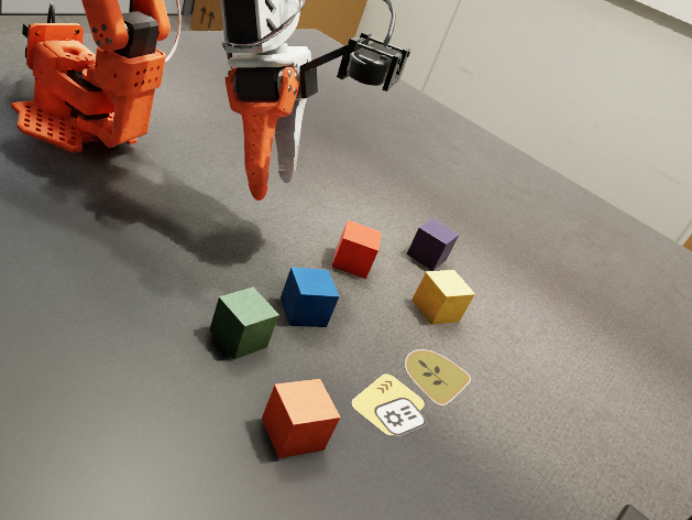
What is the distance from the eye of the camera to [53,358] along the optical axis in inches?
14.47

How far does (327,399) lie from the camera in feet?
1.226

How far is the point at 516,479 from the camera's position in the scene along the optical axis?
1.365 ft

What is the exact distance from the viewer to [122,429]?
1.138 feet

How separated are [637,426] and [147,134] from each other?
1.569ft

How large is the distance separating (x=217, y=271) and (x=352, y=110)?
0.408 meters

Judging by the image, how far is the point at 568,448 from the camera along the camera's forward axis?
45.5 cm

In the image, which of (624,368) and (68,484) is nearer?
(68,484)

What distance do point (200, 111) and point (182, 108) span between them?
20 millimetres

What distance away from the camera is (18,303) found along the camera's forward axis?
1.282ft

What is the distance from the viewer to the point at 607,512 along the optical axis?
420 mm

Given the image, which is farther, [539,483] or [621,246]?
[621,246]

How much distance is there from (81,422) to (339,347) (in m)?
0.180

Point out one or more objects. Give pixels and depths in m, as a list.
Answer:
- yellow cube (448, 300): 0.504 m
- blue cube (317, 301): 0.451 m
- orange cube (314, 412): 0.362 m
- red cube (358, 238): 0.524 m
- green cube (246, 333): 0.405 m
- purple cube (435, 247): 0.570 m

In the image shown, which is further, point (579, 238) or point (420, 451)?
point (579, 238)

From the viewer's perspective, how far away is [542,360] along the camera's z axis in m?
0.527

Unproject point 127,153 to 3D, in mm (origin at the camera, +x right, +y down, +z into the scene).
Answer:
(-194, -94, 569)

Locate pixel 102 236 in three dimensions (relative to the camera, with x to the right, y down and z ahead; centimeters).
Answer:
(-17.7, -1.7, 46.8)
